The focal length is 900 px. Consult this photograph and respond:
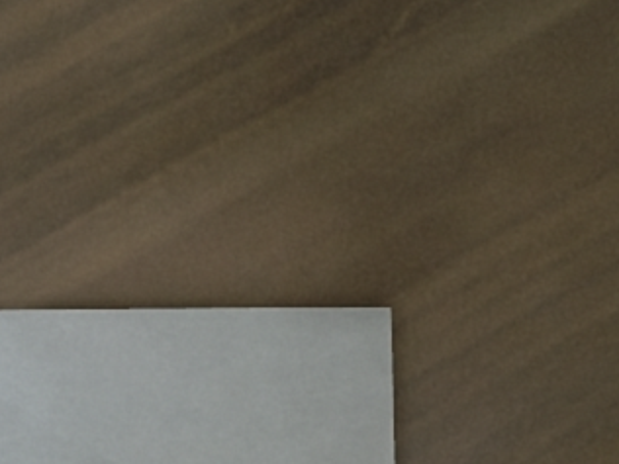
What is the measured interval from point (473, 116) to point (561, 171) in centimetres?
2.2

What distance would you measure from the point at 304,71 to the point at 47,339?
7.6cm

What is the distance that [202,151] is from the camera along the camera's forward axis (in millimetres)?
188

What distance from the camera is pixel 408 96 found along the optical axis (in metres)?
0.189

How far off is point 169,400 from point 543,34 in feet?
0.356

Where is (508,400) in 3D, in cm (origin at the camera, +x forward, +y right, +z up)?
(18.1, 4.1, -3.5)

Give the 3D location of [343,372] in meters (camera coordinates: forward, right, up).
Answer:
(0.179, 0.007, -0.028)

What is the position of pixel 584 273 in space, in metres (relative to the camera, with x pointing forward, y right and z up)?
(0.184, 0.057, -0.009)

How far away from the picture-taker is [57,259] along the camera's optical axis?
18.6cm

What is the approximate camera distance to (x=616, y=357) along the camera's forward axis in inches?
7.17

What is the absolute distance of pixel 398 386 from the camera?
0.597 ft

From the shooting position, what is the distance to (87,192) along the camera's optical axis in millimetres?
187

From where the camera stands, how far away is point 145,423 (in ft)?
0.585

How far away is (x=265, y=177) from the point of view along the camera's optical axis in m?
0.187

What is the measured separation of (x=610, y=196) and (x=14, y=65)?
0.127 m

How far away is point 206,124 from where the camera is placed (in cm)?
18.9
